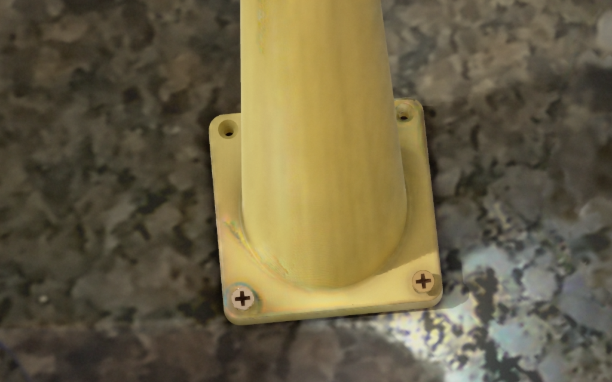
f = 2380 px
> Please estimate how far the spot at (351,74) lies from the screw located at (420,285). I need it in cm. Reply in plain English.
The segment joining the spot at (351,74) and the screw located at (420,285) has a length of 10 cm.
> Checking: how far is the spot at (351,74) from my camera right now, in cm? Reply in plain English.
The camera is separated from the spot at (351,74) by 59 cm.
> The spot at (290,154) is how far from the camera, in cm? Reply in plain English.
The distance between the lens and the spot at (290,154) is 62 cm.
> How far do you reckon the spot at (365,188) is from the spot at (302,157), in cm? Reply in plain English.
distance from the spot at (365,188) to the spot at (302,157) is roughly 3 cm
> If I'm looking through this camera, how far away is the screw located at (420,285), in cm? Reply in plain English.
In camera coordinates, the screw located at (420,285) has a depth of 67 cm.
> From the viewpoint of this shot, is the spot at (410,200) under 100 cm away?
yep
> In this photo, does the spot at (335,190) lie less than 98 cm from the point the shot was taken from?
yep
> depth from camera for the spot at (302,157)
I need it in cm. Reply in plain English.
Relative to the camera, the spot at (302,157) sits at a depth of 62 cm.
